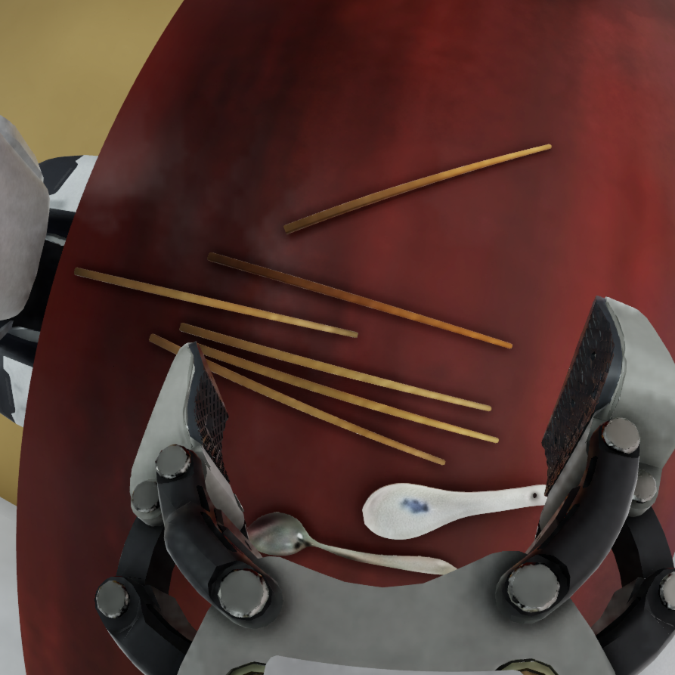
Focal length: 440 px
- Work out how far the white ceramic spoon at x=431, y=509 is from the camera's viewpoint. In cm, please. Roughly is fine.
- approximately 31 cm
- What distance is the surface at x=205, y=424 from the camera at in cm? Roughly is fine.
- approximately 11 cm
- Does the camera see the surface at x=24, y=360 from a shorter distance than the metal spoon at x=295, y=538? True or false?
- false
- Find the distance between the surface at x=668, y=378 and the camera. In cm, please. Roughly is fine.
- approximately 7 cm
